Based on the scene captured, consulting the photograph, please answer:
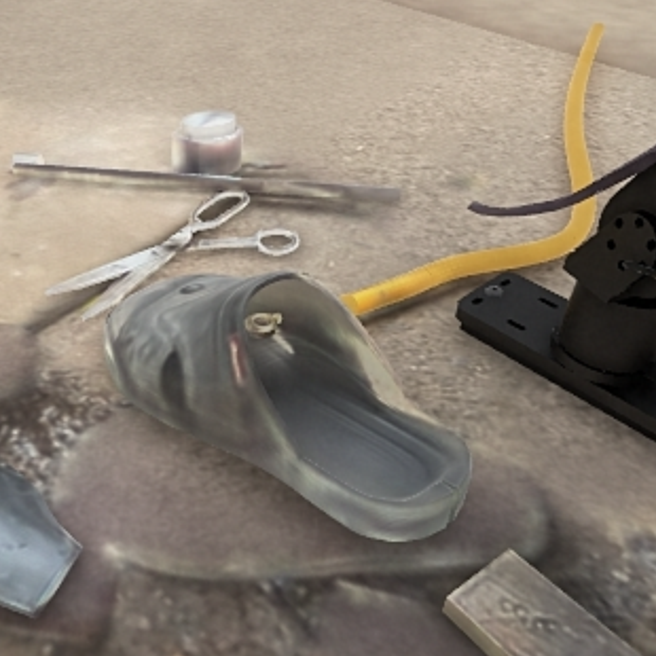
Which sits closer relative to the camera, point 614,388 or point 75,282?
point 614,388

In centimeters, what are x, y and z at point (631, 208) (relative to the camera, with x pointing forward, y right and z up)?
(40.1, 16.3, 6.4)

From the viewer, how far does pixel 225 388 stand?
1.230ft

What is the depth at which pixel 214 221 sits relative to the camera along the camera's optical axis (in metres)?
0.617

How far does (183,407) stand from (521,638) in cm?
21.1

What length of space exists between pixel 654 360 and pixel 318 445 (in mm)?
234

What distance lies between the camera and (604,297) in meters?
0.424

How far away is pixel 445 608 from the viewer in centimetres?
34.6

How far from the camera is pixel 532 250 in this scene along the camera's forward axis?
1.934 feet

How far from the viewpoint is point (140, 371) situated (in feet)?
1.359

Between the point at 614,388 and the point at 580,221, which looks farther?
the point at 580,221

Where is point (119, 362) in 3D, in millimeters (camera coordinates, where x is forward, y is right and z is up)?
(432, -129, -22)

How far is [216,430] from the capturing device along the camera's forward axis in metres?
0.393

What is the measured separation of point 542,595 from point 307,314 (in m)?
0.220

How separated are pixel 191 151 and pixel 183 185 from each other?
0.111ft

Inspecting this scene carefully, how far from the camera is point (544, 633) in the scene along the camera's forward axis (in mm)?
329
